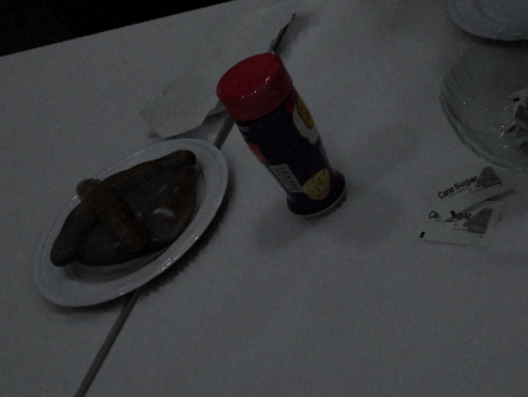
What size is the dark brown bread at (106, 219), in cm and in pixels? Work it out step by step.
Physical size ~ 11.8 cm
Opposite edges: (58, 235), (196, 192)
Size in the image = sqrt((196 - 58)**2 + (235 - 192)**2) = 145 px
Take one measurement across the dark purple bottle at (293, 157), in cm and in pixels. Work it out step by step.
Physical size ~ 4.4 cm
Opposite edges: (268, 172), (322, 141)
Size in the image = sqrt((322 - 268)**2 + (172 - 141)**2) = 62 px
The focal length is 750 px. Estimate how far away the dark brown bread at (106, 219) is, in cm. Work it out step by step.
Distance = focal length * physical size / size in the image = 750 * 11.8 / 145 = 61.0 cm
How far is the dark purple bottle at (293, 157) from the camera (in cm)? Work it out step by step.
Distance = focal length * physical size / size in the image = 750 * 4.4 / 62 = 53.2 cm
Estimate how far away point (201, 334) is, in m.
0.52
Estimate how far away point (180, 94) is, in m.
0.77
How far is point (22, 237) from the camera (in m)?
0.71
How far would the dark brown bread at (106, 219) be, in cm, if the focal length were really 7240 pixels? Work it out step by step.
Distance = focal length * physical size / size in the image = 7240 * 11.8 / 145 = 589.2 cm
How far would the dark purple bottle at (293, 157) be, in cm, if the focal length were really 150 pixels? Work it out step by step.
Distance = focal length * physical size / size in the image = 150 * 4.4 / 62 = 10.6 cm
